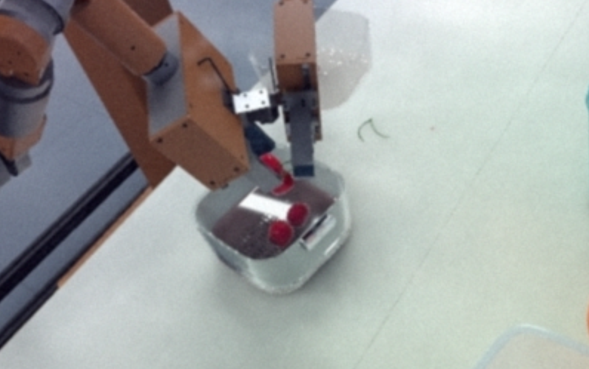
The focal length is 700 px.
In this photo, does the translucent basin near 247,240 lie less than 200 cm from the point the shot was taken from?
yes
Give me the depth of the surface at 125,187. Report lengths in centimeters.
220.6
How far back from the lens is the surface at 154,21, in centimeters?
117.7
How far from the translucent basin near 247,240 is the surface at 391,224, in centimeters?
17.1
Say whether the surface at 580,74 is located less than 120 cm from the camera that shot this.
yes
